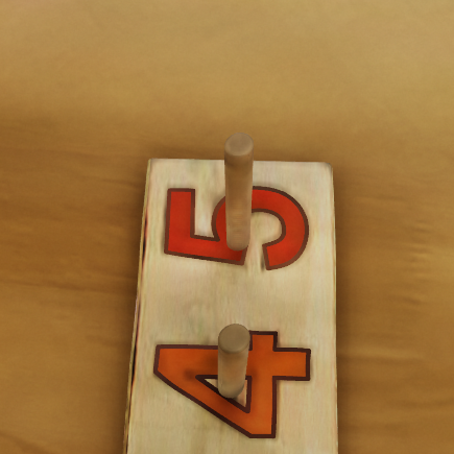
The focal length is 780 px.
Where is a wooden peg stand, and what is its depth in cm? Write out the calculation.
Pixel: (201, 311)
Endpoints: (134, 316), (336, 316)
Span in the image = 336 - 134 = 202 px
Real span ≈ 5.5 cm
Distance from the camera = focal length · real span / span in the image = 780 · 5.5 / 202 = 21.2 cm
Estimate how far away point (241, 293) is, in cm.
21.4
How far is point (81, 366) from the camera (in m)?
0.22
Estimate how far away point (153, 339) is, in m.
0.21
